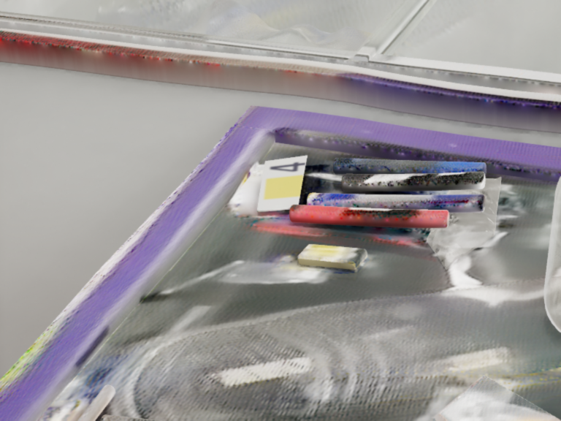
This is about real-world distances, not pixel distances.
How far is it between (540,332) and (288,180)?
12.71 inches

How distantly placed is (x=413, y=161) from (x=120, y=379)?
1.258 feet

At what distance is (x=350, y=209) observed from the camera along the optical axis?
1.223 meters

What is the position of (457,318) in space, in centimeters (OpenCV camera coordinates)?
(14.8, 9.0, 110.6)

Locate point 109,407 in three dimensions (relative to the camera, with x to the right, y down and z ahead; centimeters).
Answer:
(-13.3, 15.4, 103.6)

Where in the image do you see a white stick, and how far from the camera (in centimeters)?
(102, 402), 102.7 centimeters

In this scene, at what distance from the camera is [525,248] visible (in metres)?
1.187

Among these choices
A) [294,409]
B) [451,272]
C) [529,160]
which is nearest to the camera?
[294,409]

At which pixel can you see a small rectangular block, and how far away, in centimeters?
(341, 254), 117.7 centimeters

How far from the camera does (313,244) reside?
3.916ft

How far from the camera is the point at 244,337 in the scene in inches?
43.38

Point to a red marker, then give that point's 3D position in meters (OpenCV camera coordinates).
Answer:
[373, 220], at (0.085, 0.009, 1.213)

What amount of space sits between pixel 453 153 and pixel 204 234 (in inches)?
10.39

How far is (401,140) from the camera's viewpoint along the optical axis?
4.394 feet

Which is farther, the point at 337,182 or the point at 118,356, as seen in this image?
the point at 337,182

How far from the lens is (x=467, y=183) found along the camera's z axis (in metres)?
1.241

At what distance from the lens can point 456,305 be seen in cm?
112.1

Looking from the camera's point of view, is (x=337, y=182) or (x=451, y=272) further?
(x=337, y=182)

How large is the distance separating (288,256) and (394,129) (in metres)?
0.229

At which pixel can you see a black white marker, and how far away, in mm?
[360,183], 1273 mm

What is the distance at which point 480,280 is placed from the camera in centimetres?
115.0
